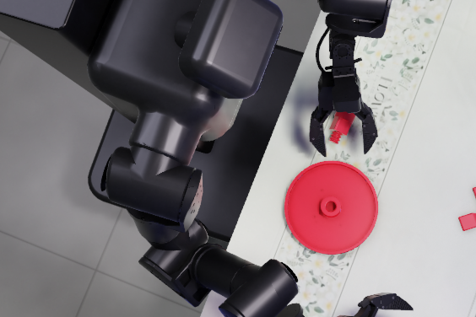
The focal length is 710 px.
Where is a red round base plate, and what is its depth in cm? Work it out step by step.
Position in the image: (326, 219)
Edges: (284, 207), (378, 207)
Size in the image = 378 - 284 = 94 px
True size ≈ 19.7 cm
Distance from the camera = focal length · true size / size in the image = 710 · 19.7 / 94 = 148.8 cm
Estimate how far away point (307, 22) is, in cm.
238.2
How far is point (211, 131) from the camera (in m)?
1.157
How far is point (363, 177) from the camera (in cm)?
150.7
